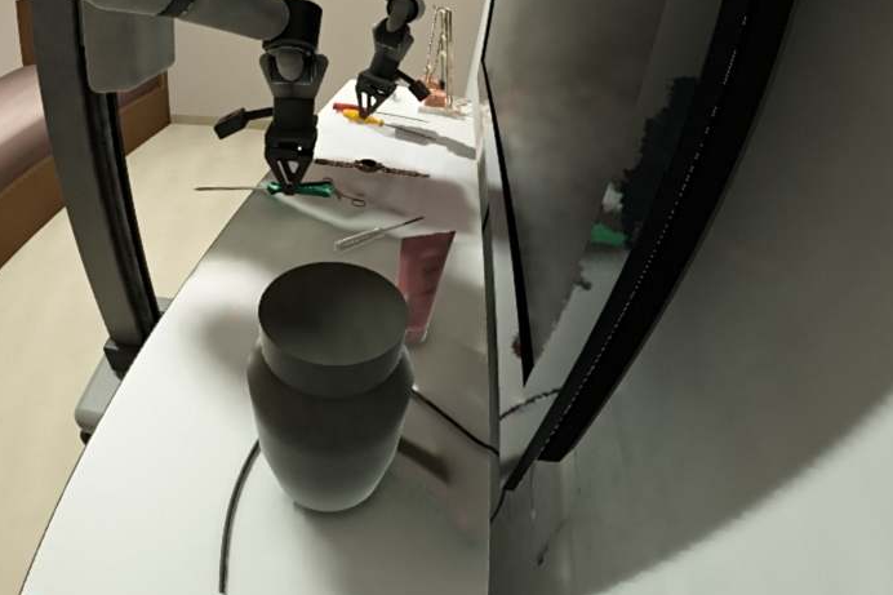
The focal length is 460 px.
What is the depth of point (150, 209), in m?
1.874
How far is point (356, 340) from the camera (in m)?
0.231
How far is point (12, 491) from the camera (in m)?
0.873
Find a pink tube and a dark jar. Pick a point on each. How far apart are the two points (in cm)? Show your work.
Pink tube: at (417, 289), depth ≈ 43.1 cm
Dark jar: at (333, 354), depth ≈ 22.2 cm
Offset across the image ≈ 6.5 cm
Depth offset = 43.1 − 22.2 = 20.9 cm
Straight-line distance = √(offset across the image² + depth offset²) = √(6.5² + 20.9²) = 21.9 cm
